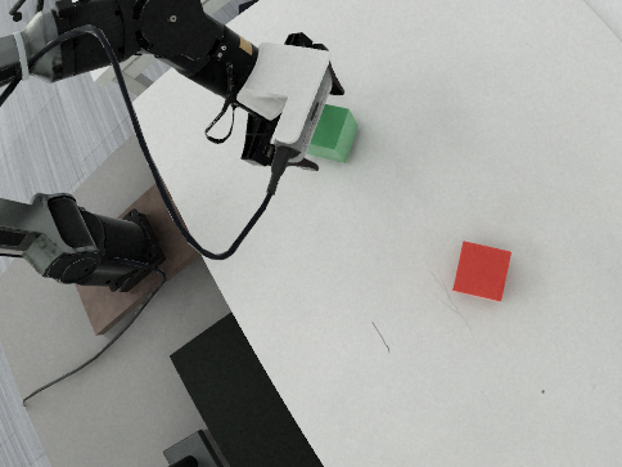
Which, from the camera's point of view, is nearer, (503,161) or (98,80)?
(503,161)

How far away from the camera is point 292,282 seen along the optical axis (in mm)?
528

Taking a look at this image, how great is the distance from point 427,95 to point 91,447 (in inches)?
28.59

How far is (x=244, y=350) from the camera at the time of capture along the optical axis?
572 millimetres

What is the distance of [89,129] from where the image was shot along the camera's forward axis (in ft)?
5.462

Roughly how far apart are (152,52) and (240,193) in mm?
266

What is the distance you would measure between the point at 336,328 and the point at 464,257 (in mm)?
168

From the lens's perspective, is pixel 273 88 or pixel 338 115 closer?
pixel 273 88

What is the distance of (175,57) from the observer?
0.343 metres

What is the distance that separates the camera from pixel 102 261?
519 mm

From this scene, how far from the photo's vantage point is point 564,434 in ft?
1.336

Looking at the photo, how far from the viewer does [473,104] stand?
1.625 feet

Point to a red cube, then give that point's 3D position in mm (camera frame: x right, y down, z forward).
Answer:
[479,282], at (163, 45, 417)

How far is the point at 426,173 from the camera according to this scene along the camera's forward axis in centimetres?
50.0

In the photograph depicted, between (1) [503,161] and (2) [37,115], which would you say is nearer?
(1) [503,161]

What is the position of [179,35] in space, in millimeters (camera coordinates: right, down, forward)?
(-103, -155, 324)

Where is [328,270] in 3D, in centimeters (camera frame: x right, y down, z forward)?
(2.0, 4.2, 51.7)

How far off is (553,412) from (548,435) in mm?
27
